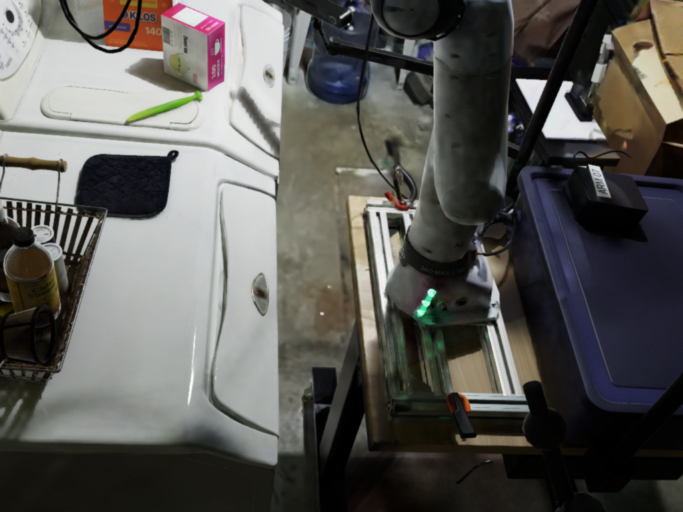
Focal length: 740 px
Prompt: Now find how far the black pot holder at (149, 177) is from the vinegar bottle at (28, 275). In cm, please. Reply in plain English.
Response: The black pot holder at (149, 177) lies at a distance from the vinegar bottle at (28, 275) of about 40 centimeters.

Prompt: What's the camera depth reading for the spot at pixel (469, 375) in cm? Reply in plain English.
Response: The range from the camera to the spot at pixel (469, 375) is 137 centimeters.

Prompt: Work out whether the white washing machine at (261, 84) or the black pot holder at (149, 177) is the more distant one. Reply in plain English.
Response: Between the white washing machine at (261, 84) and the black pot holder at (149, 177), the object deeper in the scene is the white washing machine.

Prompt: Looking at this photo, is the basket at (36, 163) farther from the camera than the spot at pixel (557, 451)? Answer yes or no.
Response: yes

